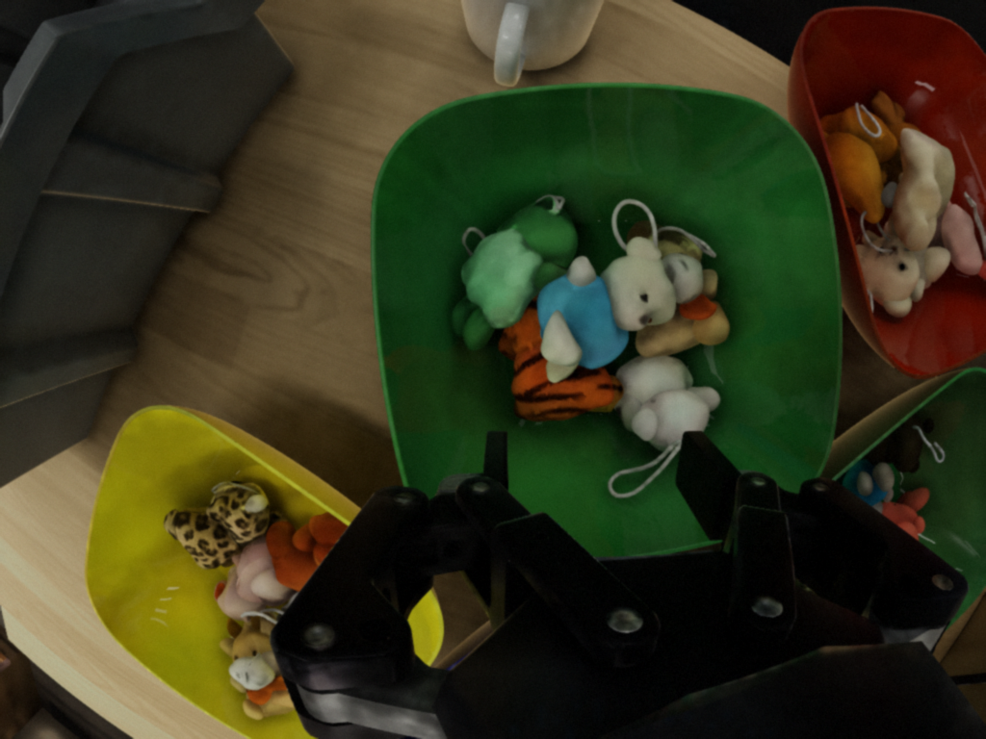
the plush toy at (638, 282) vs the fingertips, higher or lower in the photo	higher
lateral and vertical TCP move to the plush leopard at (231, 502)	0.188 metres to the left, 0.069 metres down
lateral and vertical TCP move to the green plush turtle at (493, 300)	0.036 metres to the left, 0.044 metres up
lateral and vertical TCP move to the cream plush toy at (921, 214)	0.194 metres to the right, 0.104 metres up
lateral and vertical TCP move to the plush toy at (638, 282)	0.027 metres to the right, 0.055 metres up
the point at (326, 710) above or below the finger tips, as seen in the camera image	below
